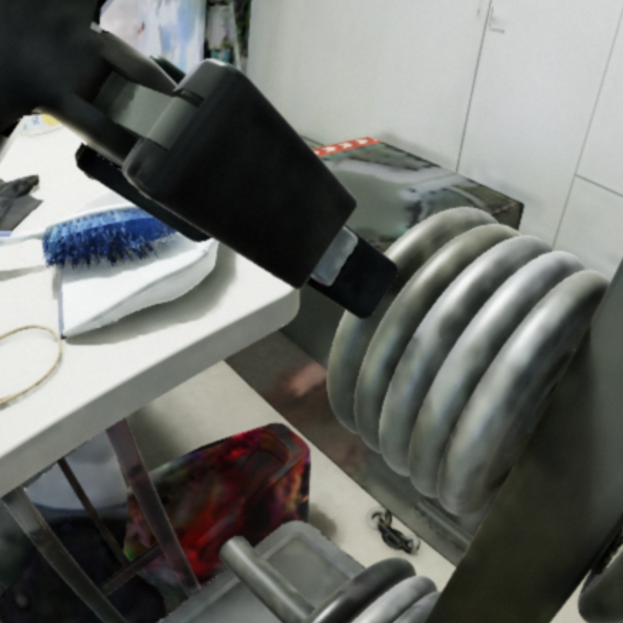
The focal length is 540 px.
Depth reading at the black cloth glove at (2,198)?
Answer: approx. 0.732 metres
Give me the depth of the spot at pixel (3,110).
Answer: approx. 0.103 metres
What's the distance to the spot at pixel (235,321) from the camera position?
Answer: approx. 0.523 metres
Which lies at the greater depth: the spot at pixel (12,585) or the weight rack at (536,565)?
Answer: the spot at pixel (12,585)
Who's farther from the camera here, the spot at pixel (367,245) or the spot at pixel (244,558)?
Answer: the spot at pixel (244,558)
